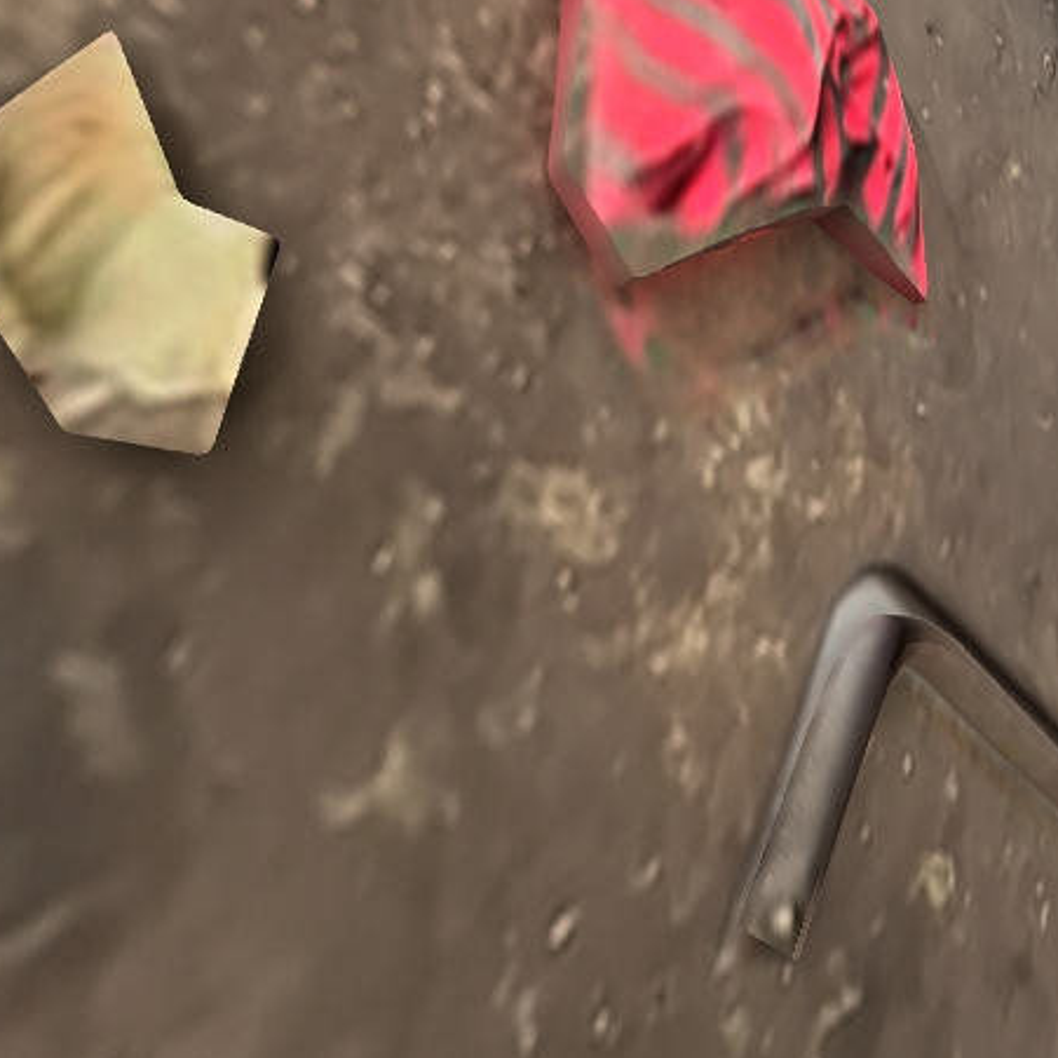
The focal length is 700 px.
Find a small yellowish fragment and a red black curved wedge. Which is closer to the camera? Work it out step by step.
Small yellowish fragment: at (130, 310), depth ≈ 10.6 cm
Red black curved wedge: at (775, 59), depth ≈ 16.9 cm
Compare the depths: 10.6 < 16.9
Closer to the camera: small yellowish fragment
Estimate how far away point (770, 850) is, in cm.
17.6
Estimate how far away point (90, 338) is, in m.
0.104
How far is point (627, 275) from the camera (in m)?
0.160
